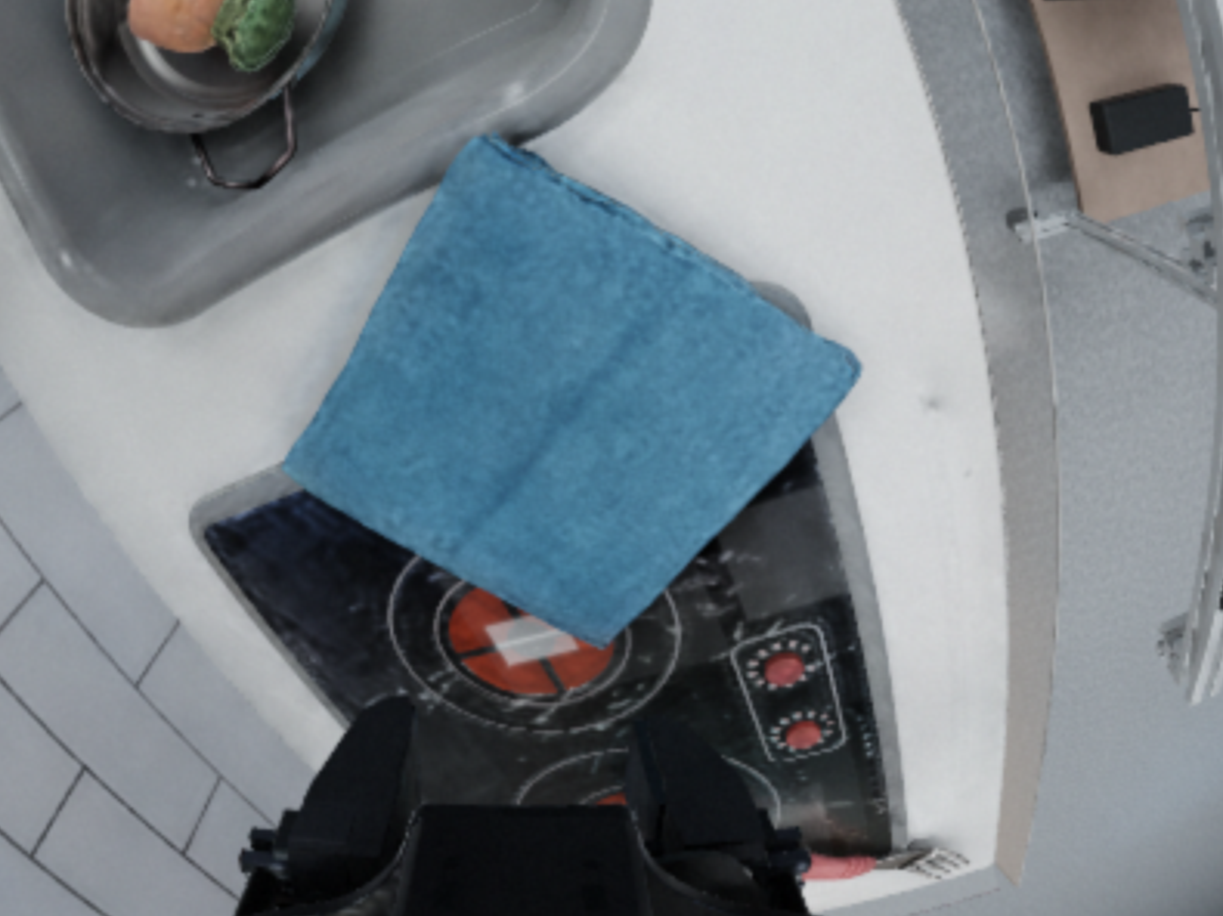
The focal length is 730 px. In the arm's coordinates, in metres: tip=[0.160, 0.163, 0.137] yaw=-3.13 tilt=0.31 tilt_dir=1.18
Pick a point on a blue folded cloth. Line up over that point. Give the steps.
Blue folded cloth: at (565, 403)
Where the gripper would land: (548, 590)
Gap right in the picture ≈ 0.003 m
Gap up in the picture ≈ 0.058 m
Picture right, in the arm's axes = (cos(yaw), sin(yaw)) = (cos(-3.13), sin(-3.13)) = (-1.000, -0.012)
Picture up, in the arm's axes = (-sin(yaw), cos(yaw)) = (0.012, -1.000)
Move = gap right × picture right + gap up × picture up = 0.003 × (-1.000, -0.012) + 0.058 × (0.012, -1.000) = (-0.002, -0.058) m
Goal = tip + move = (0.160, 0.163) + (-0.002, -0.058) = (0.158, 0.105) m
Length of the move = √((-0.002)² + (-0.058)²) = 0.058 m
Lined up already (within 0.02 m)? 0.058 ≥ 0.02, so no
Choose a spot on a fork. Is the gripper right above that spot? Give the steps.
Fork: at (853, 864)
Where the gripper would land: (548, 590)
Gap right in the picture ≈ 0.135 m
Gap up in the picture ≈ -0.147 m
Picture right, in the arm's axes = (cos(yaw), sin(yaw)) = (cos(-3.13), sin(-3.13)) = (-1.000, -0.012)
Picture up, in the arm's axes = (-sin(yaw), cos(yaw)) = (0.012, -1.000)
Move = gap right × picture right + gap up × picture up = 0.135 × (-1.000, -0.012) + (-0.147) × (0.012, -1.000) = (-0.137, 0.145) m
Goal = tip + move = (0.160, 0.163) + (-0.137, 0.145) = (0.023, 0.308) m
Length of the move = √((-0.137)² + 0.145²) = 0.199 m
Lined up (within 0.02 m)? 0.199 ≥ 0.02, so no
